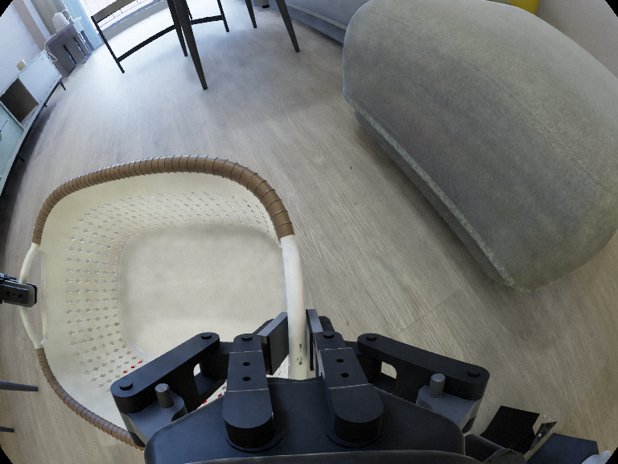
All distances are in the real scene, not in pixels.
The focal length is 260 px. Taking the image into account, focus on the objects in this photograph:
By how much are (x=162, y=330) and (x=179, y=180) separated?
221 millimetres

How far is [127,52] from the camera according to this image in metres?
1.016

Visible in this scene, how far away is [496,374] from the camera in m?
0.345

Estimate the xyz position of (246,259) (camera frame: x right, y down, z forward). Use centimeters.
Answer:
(-7.4, 3.3, 30.0)

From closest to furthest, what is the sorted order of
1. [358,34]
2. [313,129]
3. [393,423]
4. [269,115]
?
[393,423] → [358,34] → [313,129] → [269,115]

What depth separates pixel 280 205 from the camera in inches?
6.05

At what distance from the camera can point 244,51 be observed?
913 millimetres

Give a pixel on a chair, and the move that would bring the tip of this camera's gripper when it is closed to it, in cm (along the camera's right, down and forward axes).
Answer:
[182, 18], offset (-40.0, -74.3, 41.6)

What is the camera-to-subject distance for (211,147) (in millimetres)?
646

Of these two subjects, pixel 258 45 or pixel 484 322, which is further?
pixel 258 45

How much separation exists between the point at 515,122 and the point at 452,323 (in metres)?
0.350

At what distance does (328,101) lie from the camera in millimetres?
683

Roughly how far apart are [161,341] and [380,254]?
395 mm

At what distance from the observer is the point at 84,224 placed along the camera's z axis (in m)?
0.224

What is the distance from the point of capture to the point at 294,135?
2.067 feet

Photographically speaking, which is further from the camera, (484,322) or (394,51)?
(484,322)

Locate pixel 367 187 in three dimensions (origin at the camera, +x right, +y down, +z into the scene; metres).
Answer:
(0.125, -0.096, 0.542)

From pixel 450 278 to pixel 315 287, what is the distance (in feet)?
0.851
